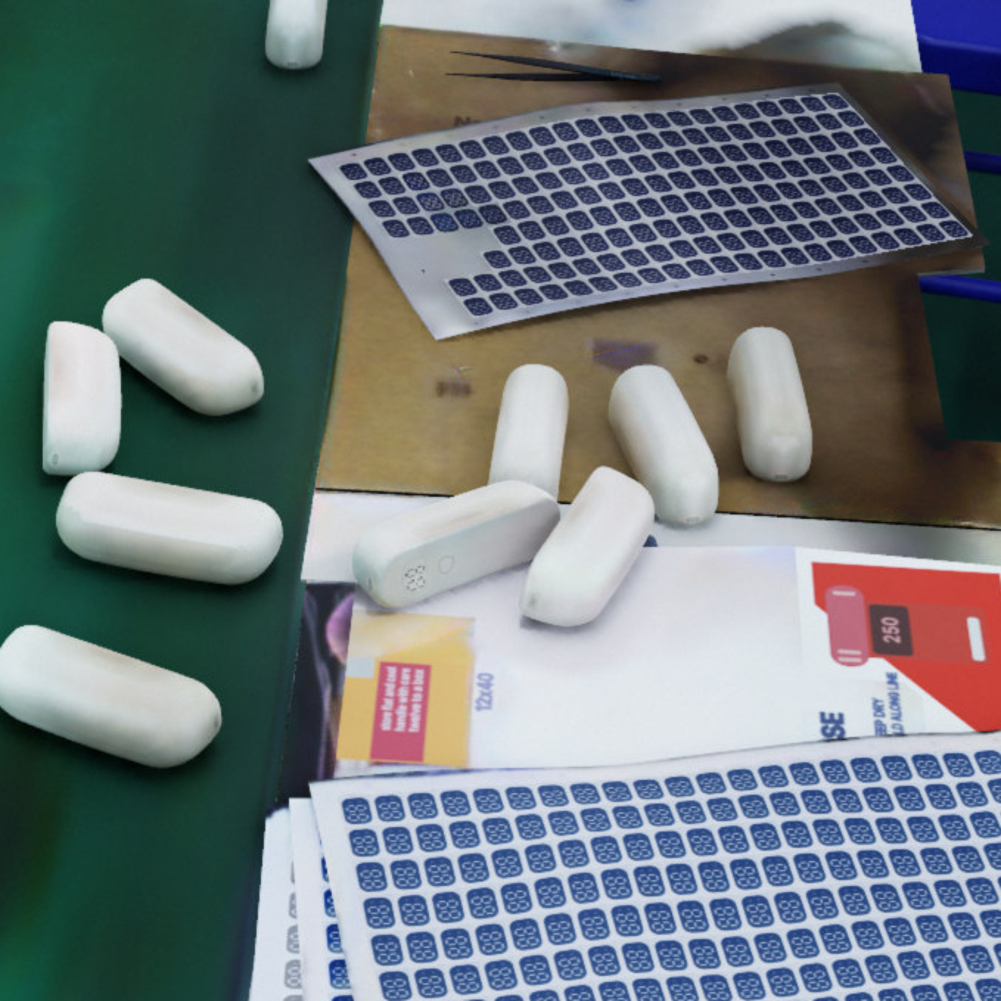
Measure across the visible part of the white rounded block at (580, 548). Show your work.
Physical span ≈ 4.2 cm
Edge pixels: (553, 529), (623, 577)
Span in pixels = √((623 − 553)² + (577 − 529)²) = 85 px
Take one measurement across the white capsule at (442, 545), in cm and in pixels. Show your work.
Physical span ≈ 10.9 cm
Edge pixels: (355, 579), (556, 503)
Span in pixels = √((556 − 355)² + (579 − 503)²) = 215 px
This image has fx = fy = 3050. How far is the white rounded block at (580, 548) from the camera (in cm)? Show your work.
Distance = focal length × physical span / span in pixels = 3050 × 4.2 / 85 = 150.7 cm
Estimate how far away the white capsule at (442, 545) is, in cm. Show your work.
Distance = focal length × physical span / span in pixels = 3050 × 10.9 / 215 = 154.6 cm
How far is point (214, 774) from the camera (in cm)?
137.2
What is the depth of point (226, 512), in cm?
147.3
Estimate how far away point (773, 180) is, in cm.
184.6
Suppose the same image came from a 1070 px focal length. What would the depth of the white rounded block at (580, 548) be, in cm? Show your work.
Distance = focal length × physical span / span in pixels = 1070 × 4.2 / 85 = 52.9 cm
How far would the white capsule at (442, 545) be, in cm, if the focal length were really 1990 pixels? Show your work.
Distance = focal length × physical span / span in pixels = 1990 × 10.9 / 215 = 100.9 cm
